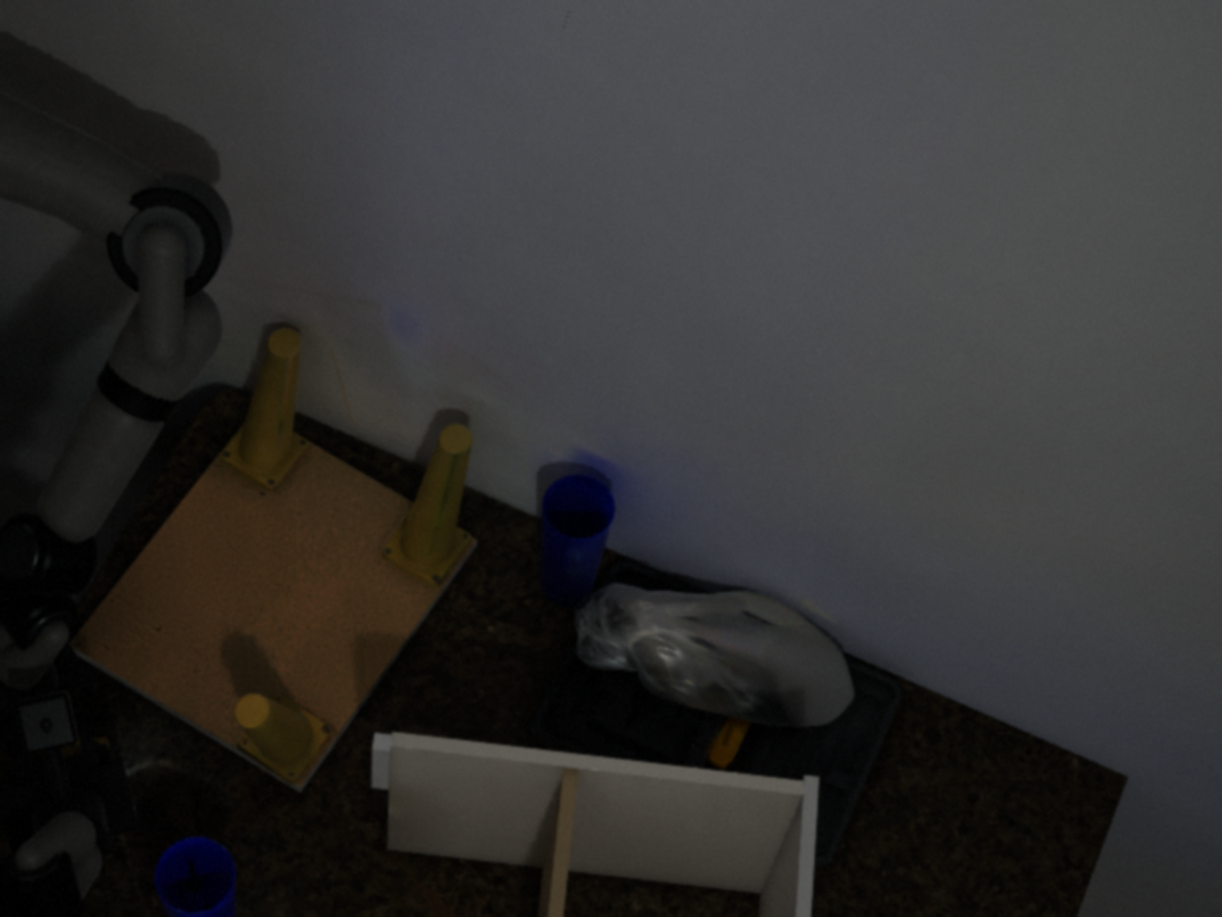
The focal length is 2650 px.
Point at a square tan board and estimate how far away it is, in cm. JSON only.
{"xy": [245, 636], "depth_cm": 237.8}
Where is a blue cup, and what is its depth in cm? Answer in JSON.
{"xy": [584, 526], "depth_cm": 239.6}
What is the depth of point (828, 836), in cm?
233.9
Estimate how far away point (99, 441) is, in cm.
205.9
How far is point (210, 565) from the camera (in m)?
2.41
